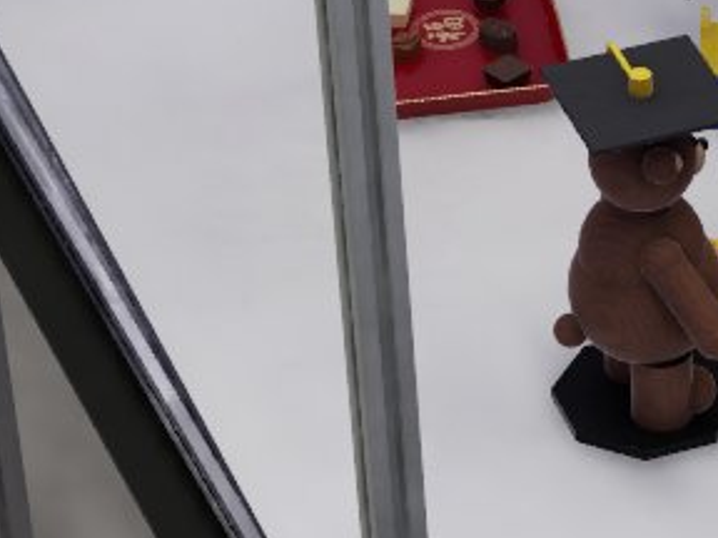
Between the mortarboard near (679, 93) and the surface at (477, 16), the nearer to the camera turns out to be the mortarboard near (679, 93).
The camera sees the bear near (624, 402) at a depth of 290 cm.
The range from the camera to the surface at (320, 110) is 322 cm.
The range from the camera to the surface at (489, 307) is 301 cm.
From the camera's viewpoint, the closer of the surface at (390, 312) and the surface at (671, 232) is the surface at (390, 312).
